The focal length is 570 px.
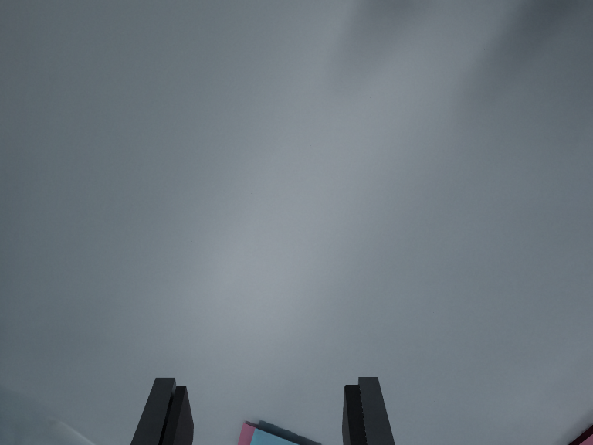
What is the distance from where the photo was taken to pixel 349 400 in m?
0.114

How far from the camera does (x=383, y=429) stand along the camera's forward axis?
107 mm

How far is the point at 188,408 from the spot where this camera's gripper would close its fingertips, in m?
0.017

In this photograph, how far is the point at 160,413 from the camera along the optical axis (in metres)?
0.111

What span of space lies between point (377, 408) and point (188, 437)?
40mm

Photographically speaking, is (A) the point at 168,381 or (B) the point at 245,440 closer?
(A) the point at 168,381

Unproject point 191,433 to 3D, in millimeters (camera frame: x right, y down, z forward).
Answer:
(-23, 45, 122)

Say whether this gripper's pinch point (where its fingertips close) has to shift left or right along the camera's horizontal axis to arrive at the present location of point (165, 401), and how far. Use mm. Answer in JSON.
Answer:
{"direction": "left", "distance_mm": 20}

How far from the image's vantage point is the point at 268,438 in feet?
0.937

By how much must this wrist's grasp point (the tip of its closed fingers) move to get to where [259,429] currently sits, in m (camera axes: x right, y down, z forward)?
(-0.012, 0.065, 0.166)

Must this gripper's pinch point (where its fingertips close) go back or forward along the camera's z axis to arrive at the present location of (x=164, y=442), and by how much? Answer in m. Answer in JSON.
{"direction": "back", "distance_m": 0.018}

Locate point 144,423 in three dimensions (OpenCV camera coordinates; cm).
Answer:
(-2.9, 3.8, 10.8)

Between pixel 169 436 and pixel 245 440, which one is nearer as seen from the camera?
pixel 169 436

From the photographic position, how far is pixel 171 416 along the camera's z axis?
0.110 meters

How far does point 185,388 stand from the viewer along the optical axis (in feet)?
0.380

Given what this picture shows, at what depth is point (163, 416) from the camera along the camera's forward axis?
11.0 centimetres

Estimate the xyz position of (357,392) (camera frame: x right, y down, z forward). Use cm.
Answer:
(1.3, 3.5, 11.6)

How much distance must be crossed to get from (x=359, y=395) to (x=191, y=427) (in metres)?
0.037

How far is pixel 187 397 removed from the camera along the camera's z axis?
0.117 m

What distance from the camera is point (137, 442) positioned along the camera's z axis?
105 mm

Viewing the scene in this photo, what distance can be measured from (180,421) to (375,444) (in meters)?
0.038

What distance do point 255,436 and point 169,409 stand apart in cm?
18.9

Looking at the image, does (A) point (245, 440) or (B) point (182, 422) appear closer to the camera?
(B) point (182, 422)
